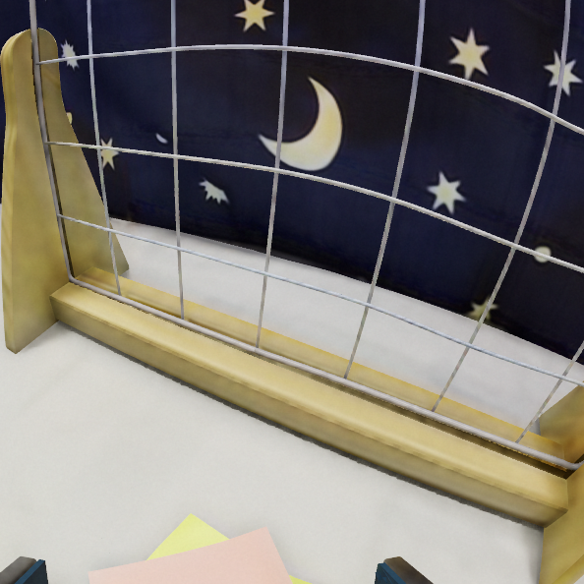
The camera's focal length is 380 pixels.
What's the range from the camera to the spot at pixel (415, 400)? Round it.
Approximately 19 centimeters.
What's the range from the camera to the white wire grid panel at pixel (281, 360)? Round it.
Approximately 20 centimeters.
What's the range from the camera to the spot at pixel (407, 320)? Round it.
Approximately 16 centimeters.
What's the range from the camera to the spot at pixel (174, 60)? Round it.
Approximately 14 centimeters.
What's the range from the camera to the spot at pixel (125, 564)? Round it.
Approximately 12 centimeters.
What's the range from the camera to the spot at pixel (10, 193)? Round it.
Approximately 17 centimeters.
